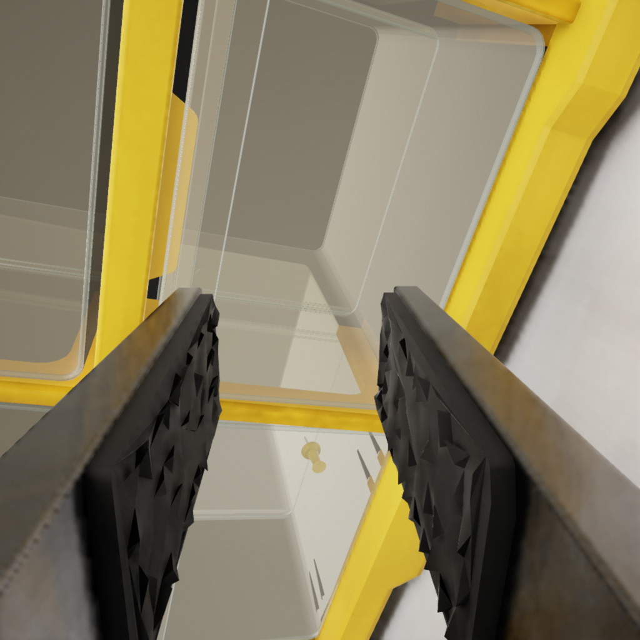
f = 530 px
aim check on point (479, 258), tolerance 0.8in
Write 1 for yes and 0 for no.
0

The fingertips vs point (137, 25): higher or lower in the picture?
The fingertips are lower in the picture.

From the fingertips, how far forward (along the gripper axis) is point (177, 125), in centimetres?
4cm in the pointing direction.

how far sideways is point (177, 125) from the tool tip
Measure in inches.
From here, 1in left.

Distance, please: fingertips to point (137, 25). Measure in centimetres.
Roughly 7cm.

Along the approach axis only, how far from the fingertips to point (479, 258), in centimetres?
6cm in the pointing direction.

